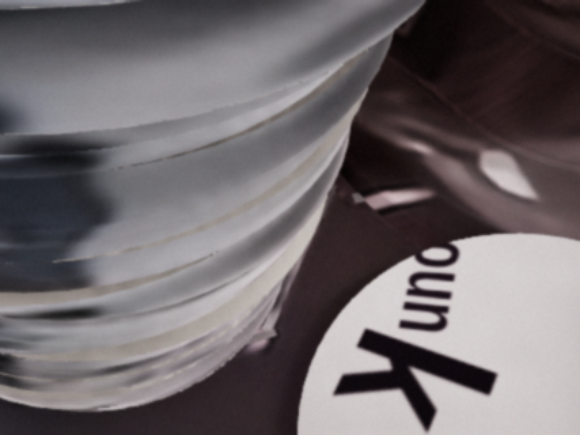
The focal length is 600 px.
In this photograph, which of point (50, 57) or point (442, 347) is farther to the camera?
point (442, 347)

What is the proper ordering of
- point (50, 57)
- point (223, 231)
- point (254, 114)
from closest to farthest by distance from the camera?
point (50, 57)
point (254, 114)
point (223, 231)

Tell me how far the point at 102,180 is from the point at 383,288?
0.513 ft

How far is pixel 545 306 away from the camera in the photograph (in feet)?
0.67

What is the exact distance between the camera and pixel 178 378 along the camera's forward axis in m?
0.20

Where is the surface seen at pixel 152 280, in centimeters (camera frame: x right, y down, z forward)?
(-2.8, 1.3, 12.3)

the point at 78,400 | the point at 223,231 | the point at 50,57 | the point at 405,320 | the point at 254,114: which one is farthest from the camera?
the point at 405,320

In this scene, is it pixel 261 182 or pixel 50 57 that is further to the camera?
pixel 261 182

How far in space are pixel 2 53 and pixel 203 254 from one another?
6.3cm

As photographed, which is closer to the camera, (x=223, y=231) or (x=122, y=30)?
(x=122, y=30)

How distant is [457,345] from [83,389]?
0.12 metres

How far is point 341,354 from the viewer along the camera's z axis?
0.22 m

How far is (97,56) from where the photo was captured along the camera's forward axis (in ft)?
0.22

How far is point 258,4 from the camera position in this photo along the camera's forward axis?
0.238ft

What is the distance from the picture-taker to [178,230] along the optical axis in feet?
0.35

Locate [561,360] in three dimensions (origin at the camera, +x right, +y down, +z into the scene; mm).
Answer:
(85, 45, 191)

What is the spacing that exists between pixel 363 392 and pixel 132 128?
0.15 m

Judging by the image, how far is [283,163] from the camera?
10.9cm

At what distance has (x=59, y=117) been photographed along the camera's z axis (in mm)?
67

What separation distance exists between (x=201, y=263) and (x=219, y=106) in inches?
2.37

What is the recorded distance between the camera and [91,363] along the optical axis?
16.1cm

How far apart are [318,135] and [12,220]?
53 millimetres

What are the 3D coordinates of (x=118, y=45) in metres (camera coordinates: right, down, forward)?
(-0.019, -0.019, 0.066)
